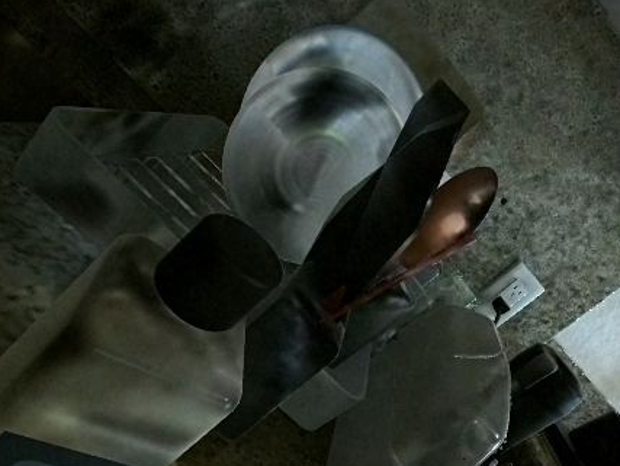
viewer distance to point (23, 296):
32.3 cm.
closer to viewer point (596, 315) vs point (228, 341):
Point (228, 341).
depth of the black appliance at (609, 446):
53.0 cm.
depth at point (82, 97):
63.0 cm.
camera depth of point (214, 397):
17.3 cm.
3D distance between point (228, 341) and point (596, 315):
72.8 cm.
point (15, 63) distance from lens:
63.7 cm.
